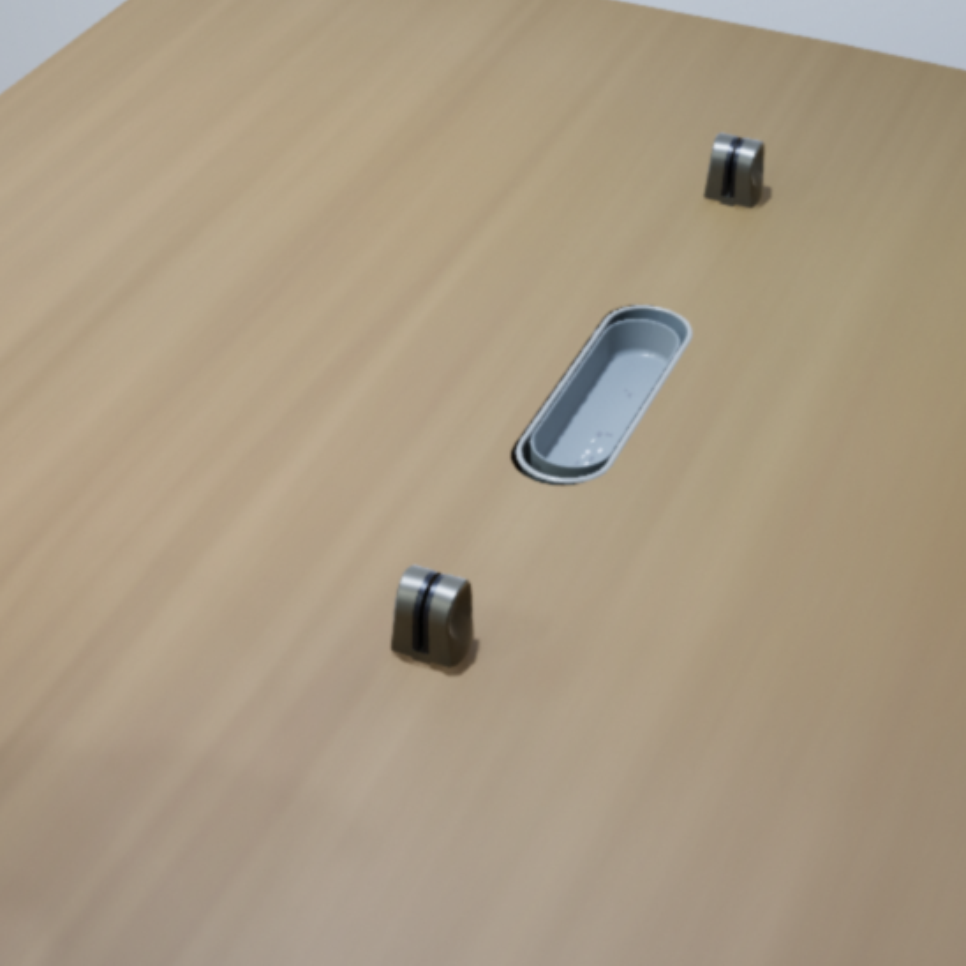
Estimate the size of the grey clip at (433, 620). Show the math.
True span: about 5.4 cm
Endpoints: (423, 662), (445, 574)
Span in the image = sqrt((445 - 423)^2 + (662 - 574)^2) = 91 px
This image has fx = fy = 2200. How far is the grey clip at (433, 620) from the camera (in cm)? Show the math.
Depth = focal length * true span / span in the image = 2200 * 5.4 / 91 = 130.5 cm
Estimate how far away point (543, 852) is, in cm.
113.8
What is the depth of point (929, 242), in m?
1.663
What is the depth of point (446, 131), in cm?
178.0
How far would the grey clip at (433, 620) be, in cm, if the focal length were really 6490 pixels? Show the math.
Depth = focal length * true span / span in the image = 6490 * 5.4 / 91 = 385.1 cm
